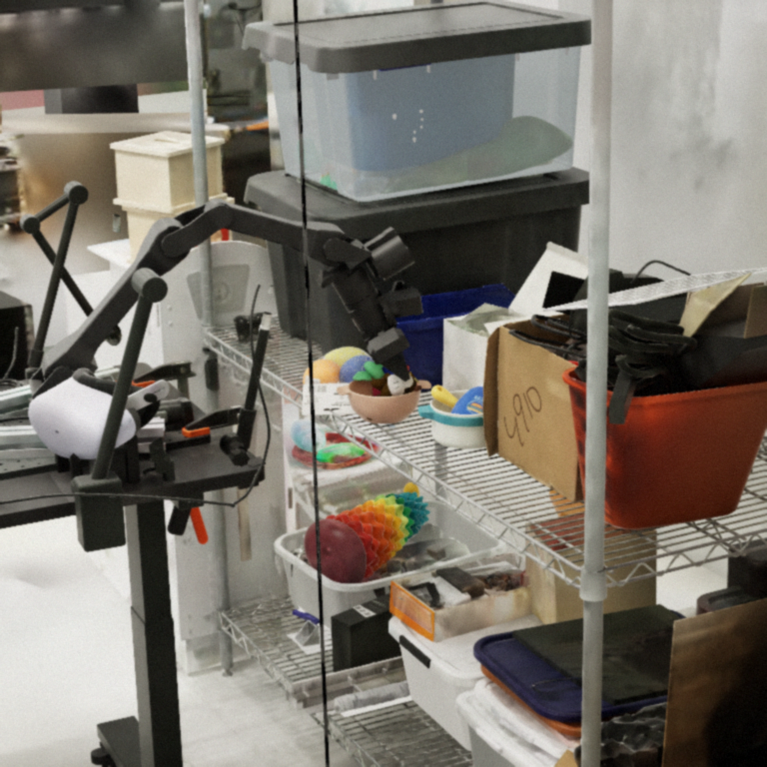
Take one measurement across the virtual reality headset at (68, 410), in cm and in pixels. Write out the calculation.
Actual size ≈ 13.6 cm
Edges: (57, 454), (79, 368)
Size in pixels = √((79 - 57)² + (454 - 368)²) = 89 px
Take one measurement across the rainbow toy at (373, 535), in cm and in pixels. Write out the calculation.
Actual size ≈ 13.2 cm
Edges: (360, 504), (385, 563)
Size in pixels = √((385 - 360)² + (563 - 504)²) = 64 px
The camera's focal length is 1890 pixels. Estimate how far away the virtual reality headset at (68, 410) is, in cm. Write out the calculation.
Distance = focal length × actual size / size in pixels = 1890 × 13.6 / 89 = 288.8 cm
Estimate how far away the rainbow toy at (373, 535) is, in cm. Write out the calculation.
Distance = focal length × actual size / size in pixels = 1890 × 13.2 / 64 = 389.8 cm
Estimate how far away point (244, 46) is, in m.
3.419
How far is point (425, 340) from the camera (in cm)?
318.8
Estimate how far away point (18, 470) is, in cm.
277.2
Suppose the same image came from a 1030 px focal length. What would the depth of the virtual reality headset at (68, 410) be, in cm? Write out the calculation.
Distance = focal length × actual size / size in pixels = 1030 × 13.6 / 89 = 157.4 cm
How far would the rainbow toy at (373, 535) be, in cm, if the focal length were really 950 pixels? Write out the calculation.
Distance = focal length × actual size / size in pixels = 950 × 13.2 / 64 = 195.9 cm
